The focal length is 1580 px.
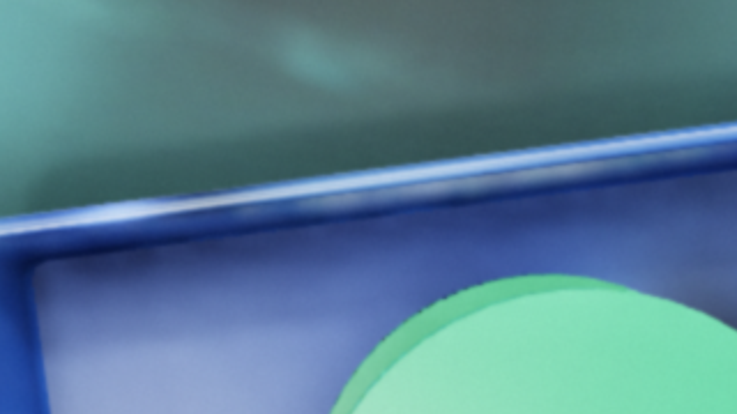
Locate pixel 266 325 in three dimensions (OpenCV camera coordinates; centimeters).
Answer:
(-1.2, 1.3, 17.9)

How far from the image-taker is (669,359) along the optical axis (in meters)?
0.149

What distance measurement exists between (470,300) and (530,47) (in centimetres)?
3.0

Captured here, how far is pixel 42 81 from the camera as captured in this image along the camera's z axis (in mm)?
181

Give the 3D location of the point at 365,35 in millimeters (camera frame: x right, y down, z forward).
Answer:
(0, -20, 181)

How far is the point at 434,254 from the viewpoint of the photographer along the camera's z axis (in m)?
0.179

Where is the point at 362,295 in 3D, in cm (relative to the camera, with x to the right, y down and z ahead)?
(-0.1, 1.0, 17.9)

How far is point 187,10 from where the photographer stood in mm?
181

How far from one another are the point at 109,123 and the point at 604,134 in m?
0.057

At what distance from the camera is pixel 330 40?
181 millimetres

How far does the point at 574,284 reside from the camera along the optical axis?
6.93 inches

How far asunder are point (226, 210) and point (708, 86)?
6.0 cm

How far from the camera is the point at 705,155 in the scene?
167 mm

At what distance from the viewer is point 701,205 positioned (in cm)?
17.9

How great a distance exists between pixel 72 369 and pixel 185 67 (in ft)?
0.120

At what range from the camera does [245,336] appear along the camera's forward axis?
179mm
